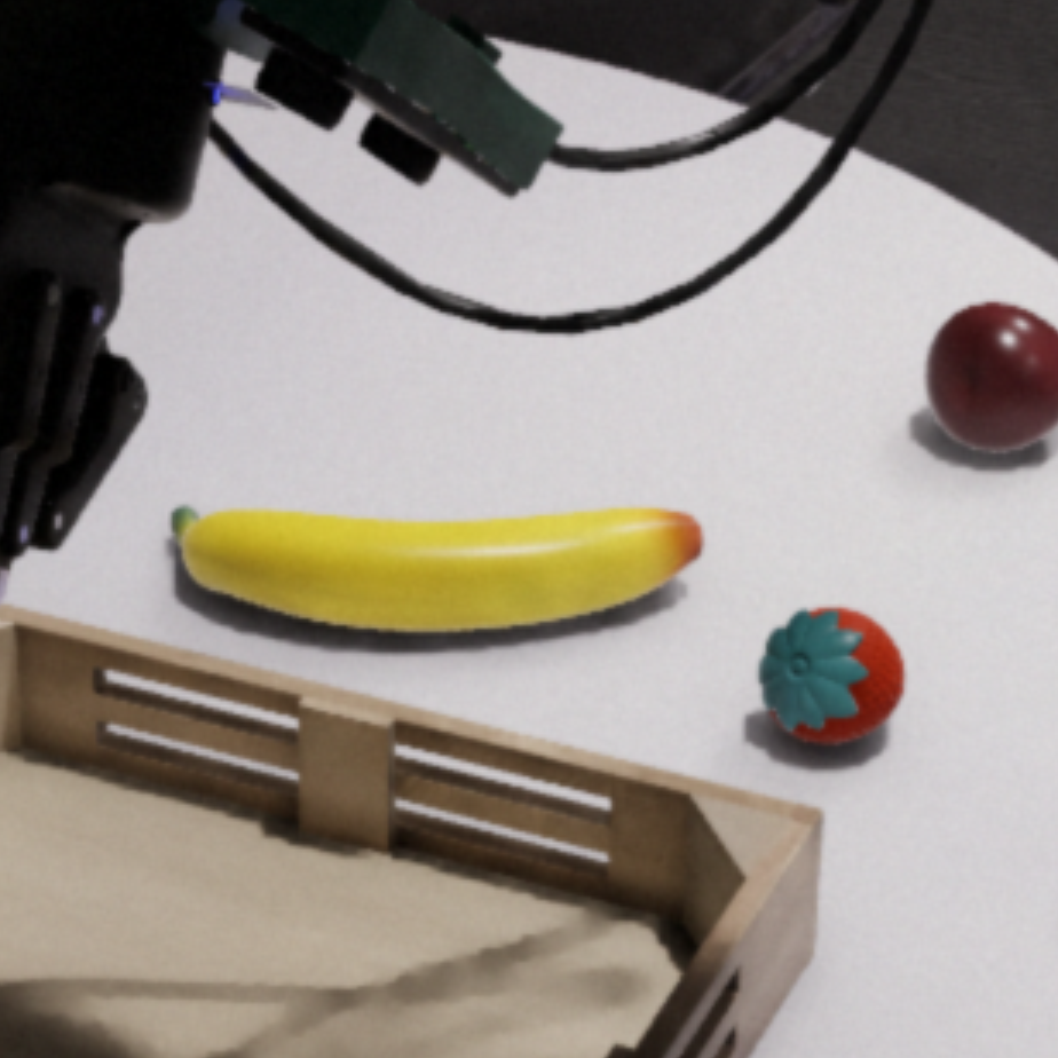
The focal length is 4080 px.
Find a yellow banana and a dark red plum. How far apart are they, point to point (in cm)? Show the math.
Yellow banana: at (293, 547), depth ~ 136.1 cm
Dark red plum: at (977, 379), depth ~ 142.9 cm
Difference across the image ~ 25.2 cm
Depth difference = 142.9 - 136.1 = 6.8 cm
Total distance = sqrt(difference across the image**2 + depth difference**2) = sqrt(25.2**2 + 6.8**2) = 26.1 cm
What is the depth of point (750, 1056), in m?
1.179
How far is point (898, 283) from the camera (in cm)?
155.9
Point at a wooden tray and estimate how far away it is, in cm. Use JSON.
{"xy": [25, 1004], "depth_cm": 121.0}
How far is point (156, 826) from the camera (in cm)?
128.2
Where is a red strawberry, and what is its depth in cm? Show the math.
Position in the image: (839, 671)
Opposite edges: (760, 674), (905, 674)
Apparent size = 905 - 760 = 145 px
Physical size ~ 4.5 cm
Depth = focal length * physical size / apparent size = 4080 * 4.5 / 145 = 126.6 cm
